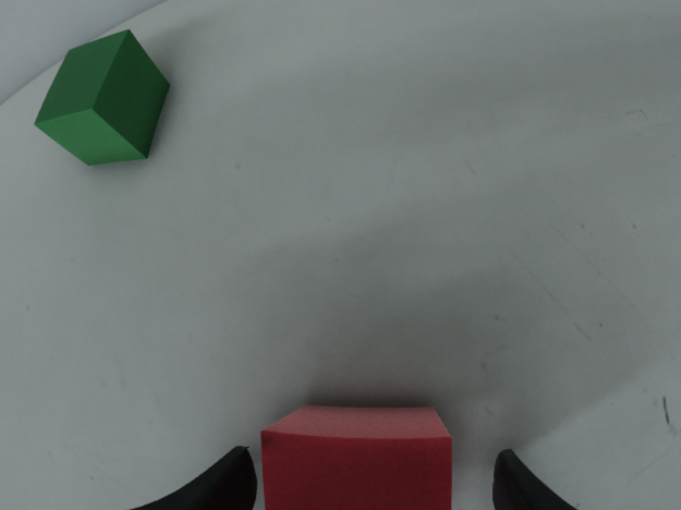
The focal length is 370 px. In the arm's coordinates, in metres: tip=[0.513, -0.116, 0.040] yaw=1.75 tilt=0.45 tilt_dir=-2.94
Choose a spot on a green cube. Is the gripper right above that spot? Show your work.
Green cube: at (101, 98)
Spot straight below the gripper: (373, 465)
Error right in the picture ≈ -0.123 m
Error up in the picture ≈ 0.142 m
Picture right, in the arm's axes = (cos(yaw), sin(yaw)) = (cos(1.75), sin(1.75)) = (-0.178, 0.984)
Picture up, in the arm's axes = (-sin(yaw), cos(yaw)) = (-0.984, -0.178)
Move = error right × picture right + error up × picture up = -0.123 × (-0.178, 0.984) + 0.142 × (-0.984, -0.178) = (-0.118, -0.146) m
New position = tip + move = (0.513, -0.116) + (-0.118, -0.146) = (0.395, -0.262) m
Length of the move = √((-0.118)² + (-0.146)²) = 0.188 m
Lined up (within 0.02 m)? 0.188 ≥ 0.02, so no
